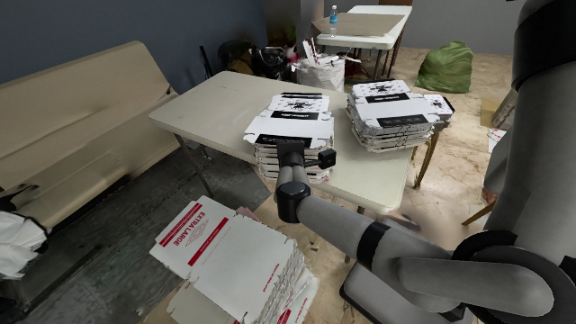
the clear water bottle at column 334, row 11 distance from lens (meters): 1.595
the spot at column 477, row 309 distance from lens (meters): 0.187
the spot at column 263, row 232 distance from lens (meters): 1.031
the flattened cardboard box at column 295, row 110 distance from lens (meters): 0.749
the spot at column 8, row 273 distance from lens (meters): 0.974
